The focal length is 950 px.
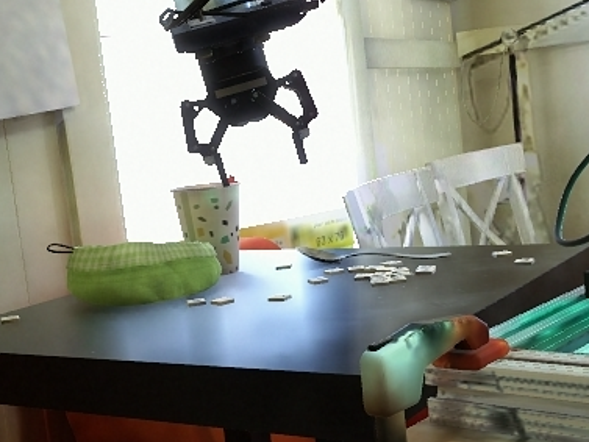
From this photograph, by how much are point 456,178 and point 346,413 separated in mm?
2111

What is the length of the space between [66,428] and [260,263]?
501 mm

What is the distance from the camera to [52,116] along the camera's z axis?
1515mm

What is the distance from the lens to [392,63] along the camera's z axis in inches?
107.25

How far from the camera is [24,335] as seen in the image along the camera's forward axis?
932 millimetres

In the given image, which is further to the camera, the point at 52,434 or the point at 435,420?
the point at 52,434

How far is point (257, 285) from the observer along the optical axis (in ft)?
3.519

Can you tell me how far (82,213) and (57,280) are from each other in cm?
11.5

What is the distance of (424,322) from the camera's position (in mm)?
497

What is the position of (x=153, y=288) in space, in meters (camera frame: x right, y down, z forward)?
(-0.151, 0.072, 1.022)

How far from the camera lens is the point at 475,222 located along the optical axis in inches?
108.23

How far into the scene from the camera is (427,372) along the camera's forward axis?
1.784 ft

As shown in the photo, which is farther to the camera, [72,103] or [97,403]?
[72,103]

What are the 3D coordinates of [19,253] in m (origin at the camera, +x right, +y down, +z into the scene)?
(-0.415, 0.050, 1.440)

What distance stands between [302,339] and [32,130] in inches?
33.11

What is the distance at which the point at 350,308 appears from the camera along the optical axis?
0.884 metres

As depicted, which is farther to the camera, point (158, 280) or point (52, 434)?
point (52, 434)
